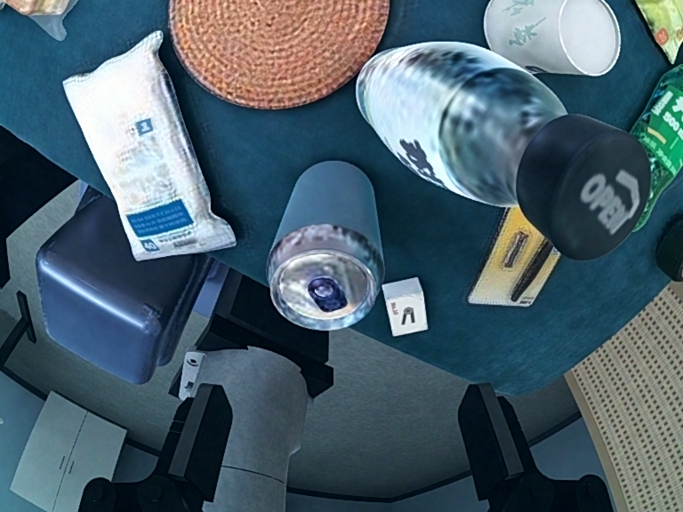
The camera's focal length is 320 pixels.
Operator: In this picture, how far from the camera is the small white box near (402, 312)?
Robot: 31.3 cm
Operator: Please tell me the depth of the drink can near (334, 274) as seen from the camera.
Robot: 16.1 cm
Operator: Looking from the camera, how much further away is the point at (294, 394) than the bottle near (500, 107)?
Robot: 28.2 cm
Operator: Depth of the point at (211, 472) from the viewer?
Robot: 8.0 cm
